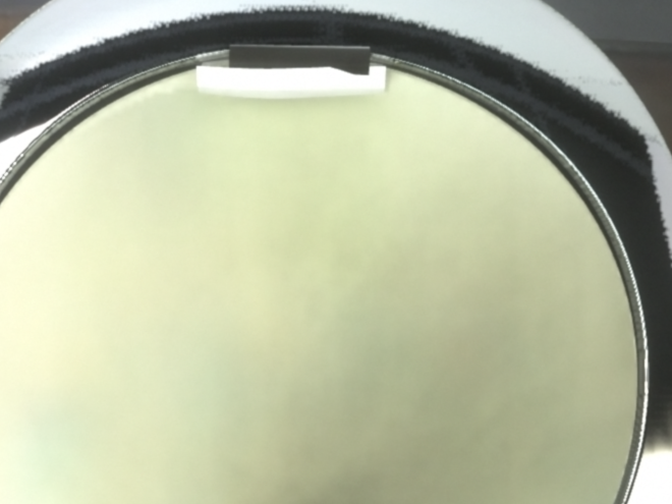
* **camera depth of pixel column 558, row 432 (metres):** 0.15
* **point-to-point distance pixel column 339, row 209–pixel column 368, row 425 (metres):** 0.03
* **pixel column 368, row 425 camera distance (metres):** 0.15
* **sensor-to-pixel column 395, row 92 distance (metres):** 0.15
